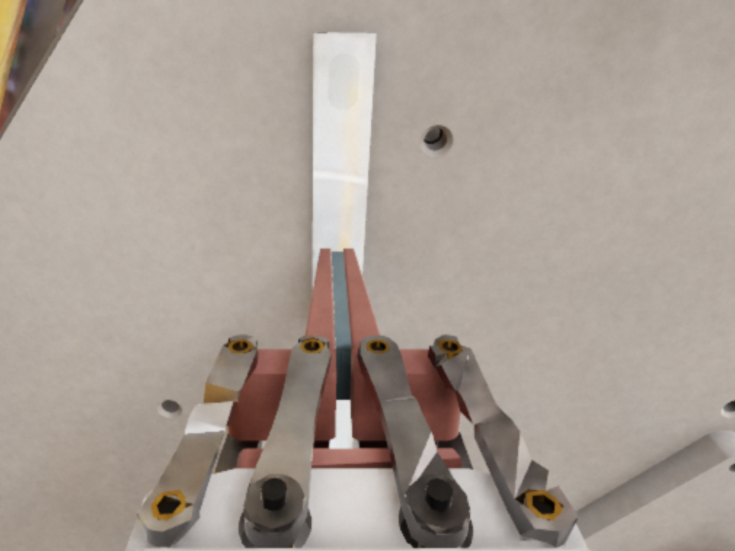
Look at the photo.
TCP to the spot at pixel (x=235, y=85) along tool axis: 17 mm.
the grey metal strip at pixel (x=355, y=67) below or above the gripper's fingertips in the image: Above.
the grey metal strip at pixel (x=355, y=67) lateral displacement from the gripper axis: Right 6 mm.
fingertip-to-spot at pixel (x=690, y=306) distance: 166 mm.
